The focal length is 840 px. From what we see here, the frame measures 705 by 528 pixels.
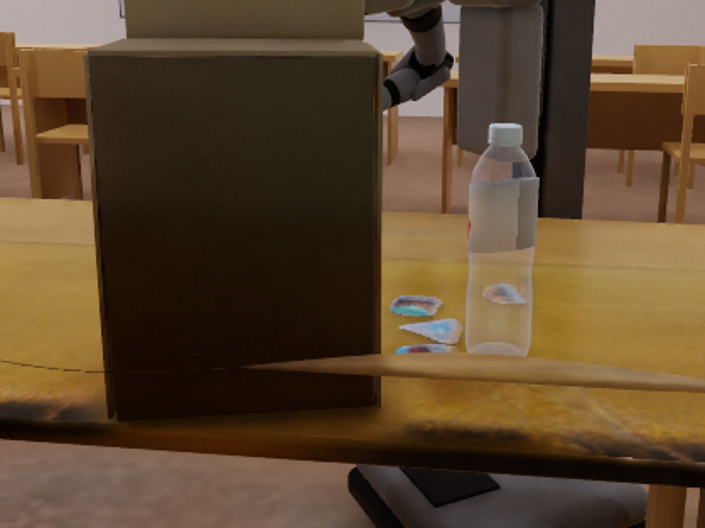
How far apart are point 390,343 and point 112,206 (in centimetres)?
32.9

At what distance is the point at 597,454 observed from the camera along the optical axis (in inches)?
25.77

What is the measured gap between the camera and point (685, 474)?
638 millimetres

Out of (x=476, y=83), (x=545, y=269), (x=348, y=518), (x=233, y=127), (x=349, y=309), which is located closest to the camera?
(x=233, y=127)

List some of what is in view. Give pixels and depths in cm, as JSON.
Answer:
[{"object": "water bottle", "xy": [503, 314], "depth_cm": 78.9}, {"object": "brown cardboard box", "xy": [213, 147], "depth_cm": 64.8}]

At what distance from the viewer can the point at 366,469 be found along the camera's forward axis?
1.840 m

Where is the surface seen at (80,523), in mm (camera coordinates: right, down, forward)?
(-600, 571, 1968)

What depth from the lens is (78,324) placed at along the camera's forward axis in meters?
0.927

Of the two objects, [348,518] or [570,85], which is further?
[348,518]

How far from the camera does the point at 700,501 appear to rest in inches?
48.49

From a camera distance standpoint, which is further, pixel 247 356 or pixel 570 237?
pixel 570 237

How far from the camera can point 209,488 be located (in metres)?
2.084

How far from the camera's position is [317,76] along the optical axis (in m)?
0.637

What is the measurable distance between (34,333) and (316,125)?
43.4 centimetres

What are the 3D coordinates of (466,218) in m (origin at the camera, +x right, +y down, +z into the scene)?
(0.210, -0.085, 1.525)

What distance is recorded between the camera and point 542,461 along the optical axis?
0.656 metres

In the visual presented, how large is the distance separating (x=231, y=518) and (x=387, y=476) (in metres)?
0.417

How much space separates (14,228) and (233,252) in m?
0.942
